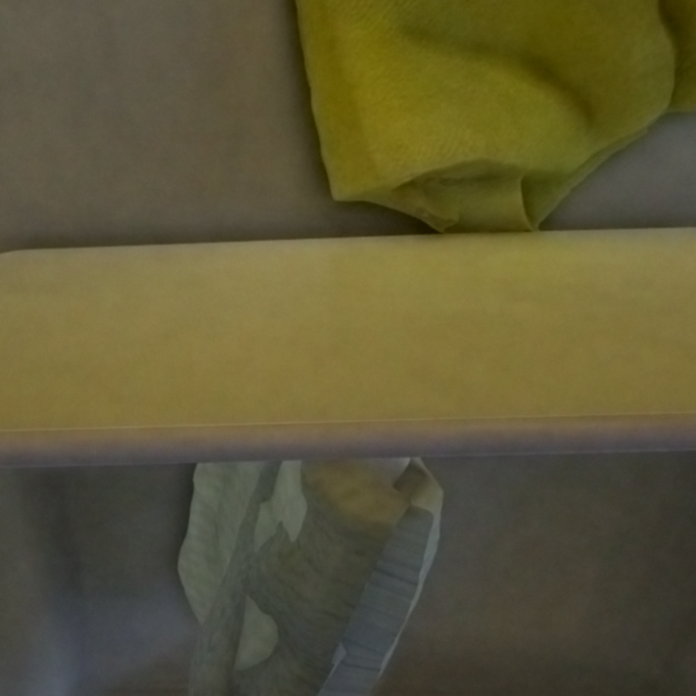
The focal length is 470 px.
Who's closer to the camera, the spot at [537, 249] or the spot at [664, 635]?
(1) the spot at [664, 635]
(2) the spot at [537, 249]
(2) the spot at [537, 249]
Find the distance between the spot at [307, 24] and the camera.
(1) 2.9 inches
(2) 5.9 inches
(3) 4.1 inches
(2) 5.9 inches
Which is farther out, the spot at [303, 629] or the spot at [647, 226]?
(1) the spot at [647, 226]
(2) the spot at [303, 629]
(1) the spot at [647, 226]
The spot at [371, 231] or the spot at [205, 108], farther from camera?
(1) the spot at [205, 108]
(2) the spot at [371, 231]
(2) the spot at [371, 231]
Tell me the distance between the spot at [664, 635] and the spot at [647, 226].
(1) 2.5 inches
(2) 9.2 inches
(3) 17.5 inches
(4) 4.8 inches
(2) 9.2 inches
